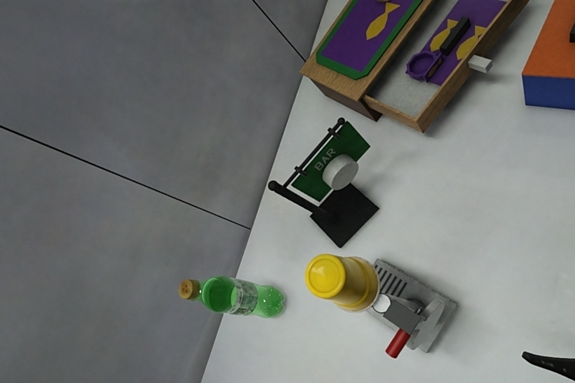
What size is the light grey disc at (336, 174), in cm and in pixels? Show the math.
Actual size: about 5.3 cm
Edges: (327, 184), (352, 159)
Size in the image = sqrt((352 - 327)^2 + (184 - 159)^2) = 35 px
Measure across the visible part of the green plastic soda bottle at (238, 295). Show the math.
Actual size: about 6.1 cm
Edges: (235, 315), (241, 279)
Size in the image = sqrt((241 - 235)^2 + (315 - 279)^2) = 36 px
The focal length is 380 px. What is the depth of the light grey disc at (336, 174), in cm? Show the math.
Depth = focal length * actual size / size in the image = 380 * 5.3 / 35 = 57.5 cm
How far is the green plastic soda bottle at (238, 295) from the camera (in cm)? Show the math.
Depth = focal length * actual size / size in the image = 380 * 6.1 / 36 = 64.4 cm
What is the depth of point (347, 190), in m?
0.712
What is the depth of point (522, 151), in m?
0.566
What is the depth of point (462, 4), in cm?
62.1
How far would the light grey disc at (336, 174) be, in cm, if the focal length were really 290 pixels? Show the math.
Depth = focal length * actual size / size in the image = 290 * 5.3 / 35 = 43.9 cm
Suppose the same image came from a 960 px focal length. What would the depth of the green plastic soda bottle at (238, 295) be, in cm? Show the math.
Depth = focal length * actual size / size in the image = 960 * 6.1 / 36 = 162.7 cm
